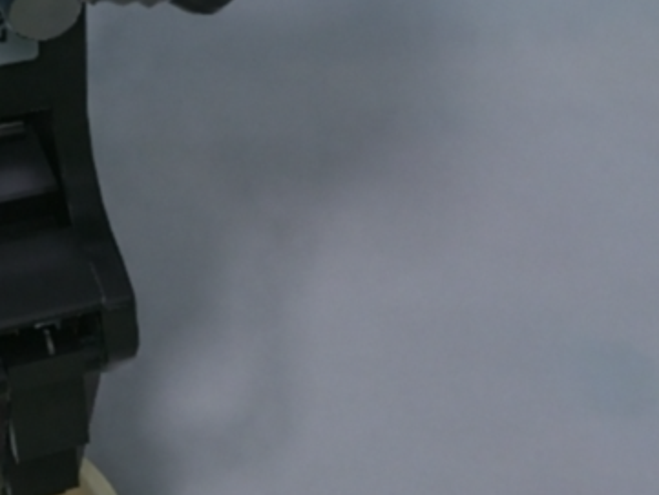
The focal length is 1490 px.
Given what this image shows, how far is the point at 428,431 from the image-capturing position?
294 mm

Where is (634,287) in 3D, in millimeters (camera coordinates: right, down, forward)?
(67, 9, 328)

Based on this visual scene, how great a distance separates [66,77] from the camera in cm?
19.1

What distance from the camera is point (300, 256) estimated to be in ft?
1.065

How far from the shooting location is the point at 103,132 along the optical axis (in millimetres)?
347

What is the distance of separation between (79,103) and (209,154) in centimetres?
15.0

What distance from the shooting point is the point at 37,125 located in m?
0.206

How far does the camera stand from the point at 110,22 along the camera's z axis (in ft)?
1.233

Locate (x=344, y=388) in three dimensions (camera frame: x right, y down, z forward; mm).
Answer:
(3, 28, 300)

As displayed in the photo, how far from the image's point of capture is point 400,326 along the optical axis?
313 millimetres

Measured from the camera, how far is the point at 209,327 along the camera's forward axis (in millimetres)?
308

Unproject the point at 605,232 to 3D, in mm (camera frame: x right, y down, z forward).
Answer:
(63, -3, 340)

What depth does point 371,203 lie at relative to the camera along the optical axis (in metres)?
0.339

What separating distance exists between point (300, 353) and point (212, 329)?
0.061 ft
